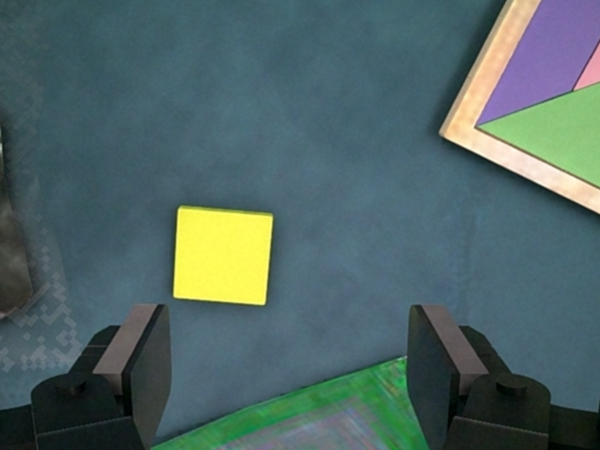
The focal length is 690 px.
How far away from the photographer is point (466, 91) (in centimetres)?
24.5

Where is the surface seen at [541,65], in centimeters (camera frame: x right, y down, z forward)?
(8.4, -5.5, 24.3)

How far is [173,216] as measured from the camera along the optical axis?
26.1 cm

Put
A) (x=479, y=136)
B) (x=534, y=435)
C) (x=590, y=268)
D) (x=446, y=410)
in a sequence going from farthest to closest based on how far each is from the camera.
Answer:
(x=590, y=268) → (x=479, y=136) → (x=446, y=410) → (x=534, y=435)

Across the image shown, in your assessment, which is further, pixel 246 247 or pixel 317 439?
pixel 317 439

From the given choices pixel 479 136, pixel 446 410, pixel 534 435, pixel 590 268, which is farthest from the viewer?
pixel 590 268

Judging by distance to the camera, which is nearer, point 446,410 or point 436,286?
point 446,410

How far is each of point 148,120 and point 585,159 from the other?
0.159 m

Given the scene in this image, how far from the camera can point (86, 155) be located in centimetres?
25.5

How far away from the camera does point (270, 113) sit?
0.829 ft

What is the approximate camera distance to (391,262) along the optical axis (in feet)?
0.879

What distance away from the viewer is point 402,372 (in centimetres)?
27.7

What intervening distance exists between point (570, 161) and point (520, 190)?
0.82 inches

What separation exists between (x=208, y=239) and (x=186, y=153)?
33 mm

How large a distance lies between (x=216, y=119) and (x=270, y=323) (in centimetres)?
8.2

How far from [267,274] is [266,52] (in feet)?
0.269

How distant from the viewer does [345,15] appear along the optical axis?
0.246m

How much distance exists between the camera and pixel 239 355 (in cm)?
27.6

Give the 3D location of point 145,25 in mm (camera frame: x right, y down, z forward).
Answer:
(-55, -70, 244)

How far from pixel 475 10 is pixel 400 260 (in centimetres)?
9.5

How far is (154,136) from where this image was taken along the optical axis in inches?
9.98

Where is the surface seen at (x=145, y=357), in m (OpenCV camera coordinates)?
(-0.029, 0.025, 0.129)
